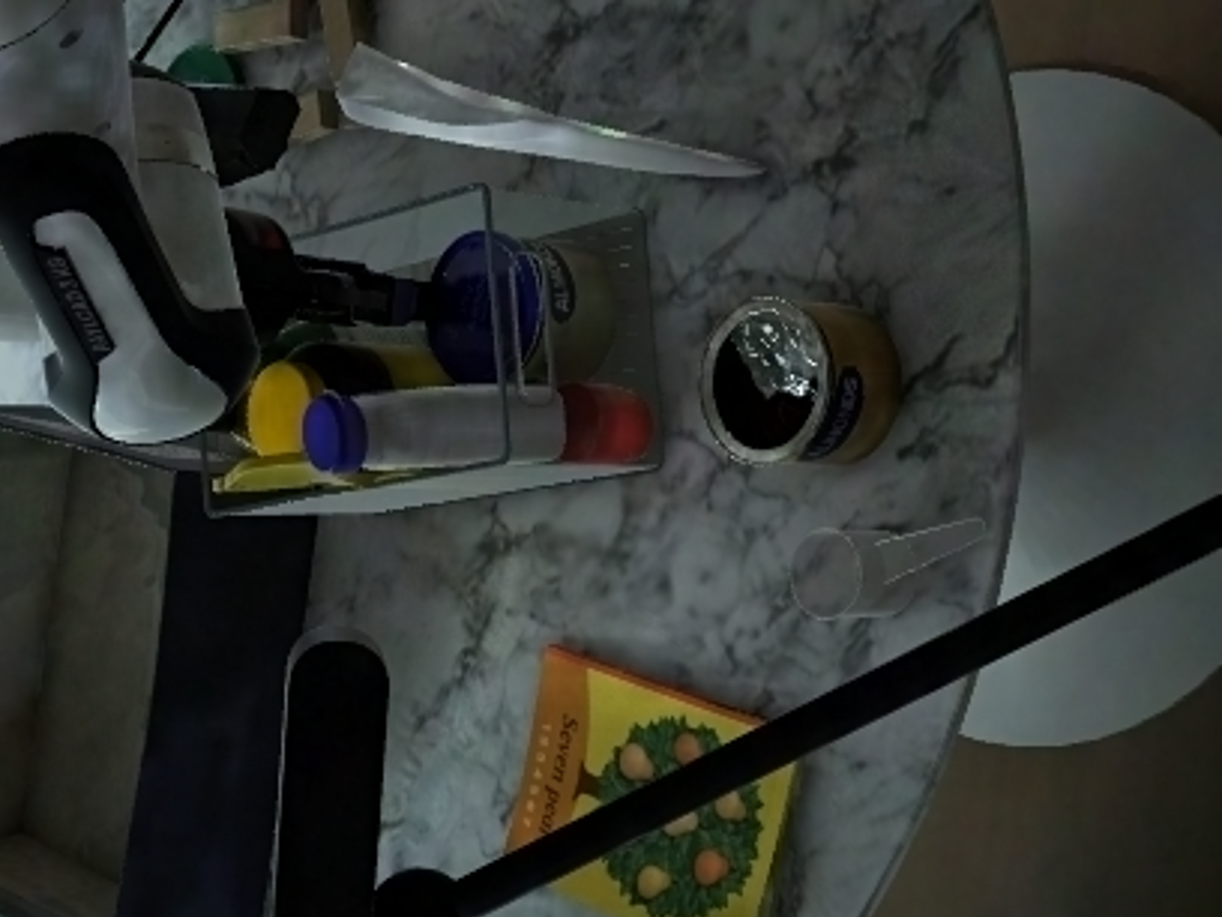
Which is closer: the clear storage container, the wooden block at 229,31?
The clear storage container is closer.
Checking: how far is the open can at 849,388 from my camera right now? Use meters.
It's 1.44 m away.
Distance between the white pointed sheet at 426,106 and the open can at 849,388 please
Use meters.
Just about 0.25 m.
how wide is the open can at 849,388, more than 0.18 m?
no
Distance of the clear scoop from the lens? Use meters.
Looks like 1.44 m.
